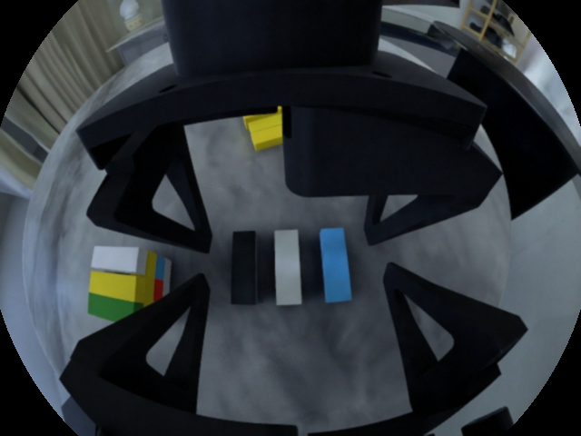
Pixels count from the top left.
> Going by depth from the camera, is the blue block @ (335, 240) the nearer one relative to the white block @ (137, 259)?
No
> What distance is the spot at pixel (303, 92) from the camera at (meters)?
Around 0.030 m.
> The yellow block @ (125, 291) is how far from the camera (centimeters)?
9.6 cm.
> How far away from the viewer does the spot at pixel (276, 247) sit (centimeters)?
It's about 14.1 cm away.
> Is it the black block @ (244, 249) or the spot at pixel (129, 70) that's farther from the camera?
It would be the spot at pixel (129, 70).
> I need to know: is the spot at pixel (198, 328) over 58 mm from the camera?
Yes
